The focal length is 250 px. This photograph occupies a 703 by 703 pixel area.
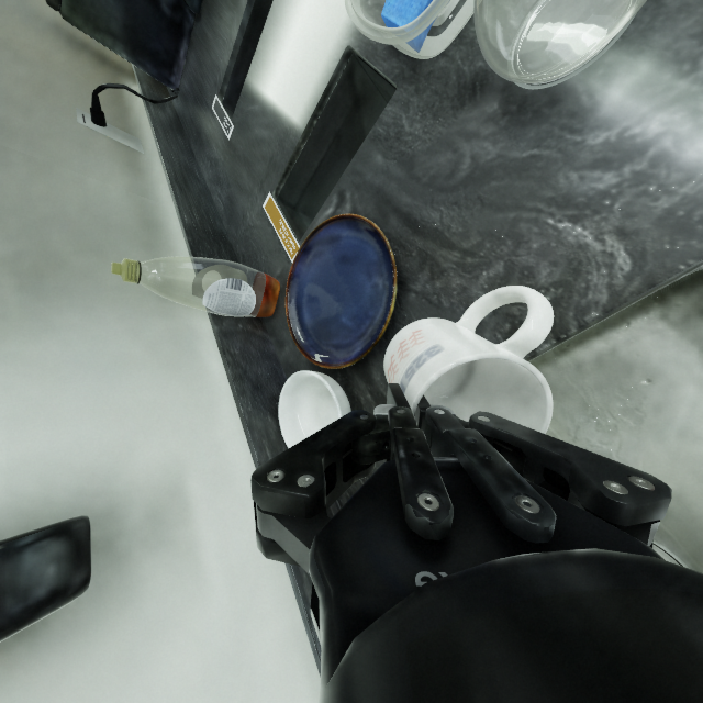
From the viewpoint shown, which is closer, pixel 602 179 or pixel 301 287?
pixel 602 179

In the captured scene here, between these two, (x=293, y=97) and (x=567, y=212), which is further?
(x=293, y=97)

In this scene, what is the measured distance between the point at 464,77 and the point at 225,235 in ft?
1.848

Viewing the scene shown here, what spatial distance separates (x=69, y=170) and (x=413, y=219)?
63.0cm

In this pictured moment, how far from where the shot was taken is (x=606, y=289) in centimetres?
20.1

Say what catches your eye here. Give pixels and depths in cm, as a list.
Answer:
- clear soap bottle (218, 281): 39.9 cm
- dark blue plate (330, 265): 39.1 cm

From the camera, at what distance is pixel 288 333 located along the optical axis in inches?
18.60

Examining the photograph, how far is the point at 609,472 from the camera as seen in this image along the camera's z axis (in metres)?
0.080

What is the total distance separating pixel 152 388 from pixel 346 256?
32.2cm

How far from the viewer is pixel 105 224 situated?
437 millimetres

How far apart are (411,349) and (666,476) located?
35.4 cm

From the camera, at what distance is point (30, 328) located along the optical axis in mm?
289

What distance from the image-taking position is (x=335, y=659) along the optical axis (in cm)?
4.1

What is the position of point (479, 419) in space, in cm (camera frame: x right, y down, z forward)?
(5.8, 3.0, 11.3)

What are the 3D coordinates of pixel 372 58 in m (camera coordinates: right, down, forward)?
(0.030, -0.405, 0.346)

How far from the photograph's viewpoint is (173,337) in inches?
15.44

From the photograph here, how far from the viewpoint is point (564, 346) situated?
1.038 feet

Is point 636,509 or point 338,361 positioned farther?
point 338,361
